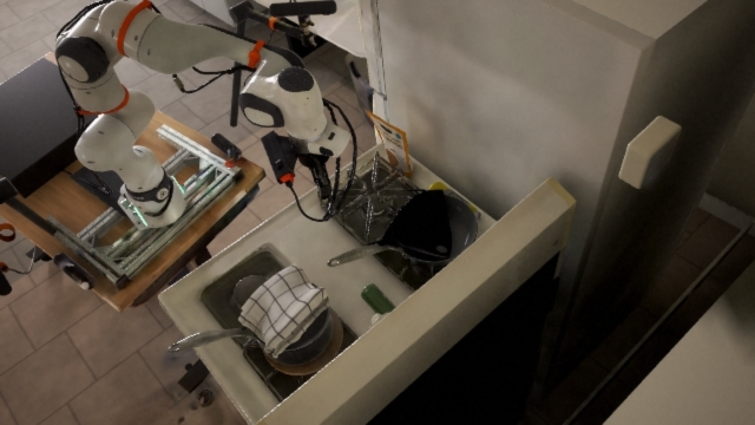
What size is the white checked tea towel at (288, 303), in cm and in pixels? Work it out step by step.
True size ≈ 15.3 cm
Edge pixels: (257, 335), (310, 282)
Size in the image = √((310 - 257)² + (335 - 282)²) = 75 px
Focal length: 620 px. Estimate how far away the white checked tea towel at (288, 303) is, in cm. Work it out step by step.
Distance = focal length × true size / size in the image = 620 × 15.3 / 75 = 126.5 cm
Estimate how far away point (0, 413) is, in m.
2.361
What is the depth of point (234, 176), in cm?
194.9
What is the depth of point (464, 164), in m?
1.601
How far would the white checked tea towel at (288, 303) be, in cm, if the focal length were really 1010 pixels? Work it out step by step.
Distance = focal length × true size / size in the image = 1010 × 15.3 / 75 = 206.0 cm
